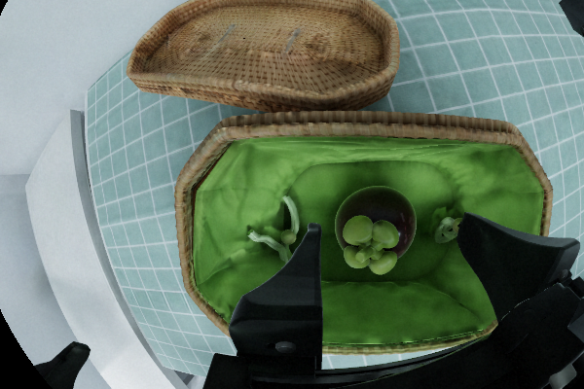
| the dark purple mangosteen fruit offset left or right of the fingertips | Left 1 centimeter |
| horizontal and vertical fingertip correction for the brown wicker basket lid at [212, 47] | Left 15 centimeters, up 12 centimeters |
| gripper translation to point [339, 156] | Left 2 centimeters, up 2 centimeters, forward 8 centimeters |
